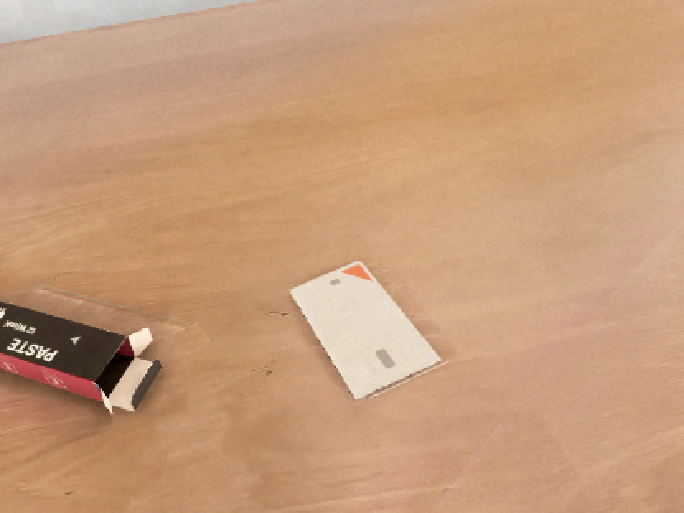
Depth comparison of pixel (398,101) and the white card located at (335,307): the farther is pixel (398,101).
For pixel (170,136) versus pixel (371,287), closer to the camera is pixel (371,287).
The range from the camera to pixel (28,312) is 31.9 centimetres.
